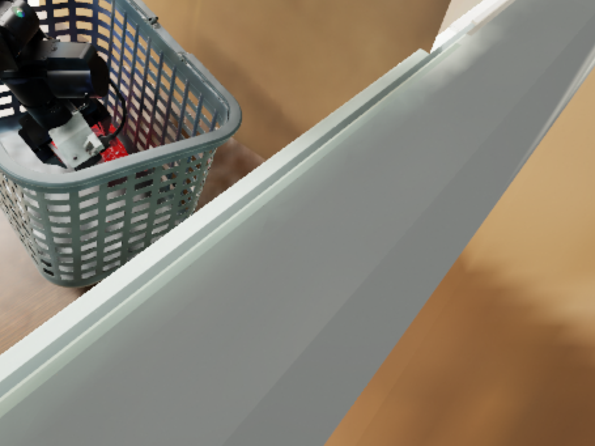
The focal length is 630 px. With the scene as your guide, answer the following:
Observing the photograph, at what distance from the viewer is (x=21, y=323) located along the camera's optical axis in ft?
2.871

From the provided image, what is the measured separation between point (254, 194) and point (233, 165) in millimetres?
590

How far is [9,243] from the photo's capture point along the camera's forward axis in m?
0.955

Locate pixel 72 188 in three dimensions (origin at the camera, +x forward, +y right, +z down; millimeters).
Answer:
(702, -243, -37)

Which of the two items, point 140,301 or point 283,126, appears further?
point 283,126

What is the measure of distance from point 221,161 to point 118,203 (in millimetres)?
224

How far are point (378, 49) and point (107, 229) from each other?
0.490m

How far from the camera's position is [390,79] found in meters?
0.811

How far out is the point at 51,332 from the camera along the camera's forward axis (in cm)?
47.8

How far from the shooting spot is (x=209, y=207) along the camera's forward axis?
0.593 metres

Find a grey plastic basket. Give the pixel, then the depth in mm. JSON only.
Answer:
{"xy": [83, 221], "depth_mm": 780}

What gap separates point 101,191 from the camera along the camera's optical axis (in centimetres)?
75.6

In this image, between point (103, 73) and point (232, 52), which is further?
point (232, 52)

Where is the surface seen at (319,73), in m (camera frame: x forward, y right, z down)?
(1.019, 0.037, -0.244)

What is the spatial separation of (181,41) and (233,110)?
412 millimetres

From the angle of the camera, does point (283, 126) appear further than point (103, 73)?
Yes

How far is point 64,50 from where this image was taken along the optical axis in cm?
83.6

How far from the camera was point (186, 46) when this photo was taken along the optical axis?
1167 mm
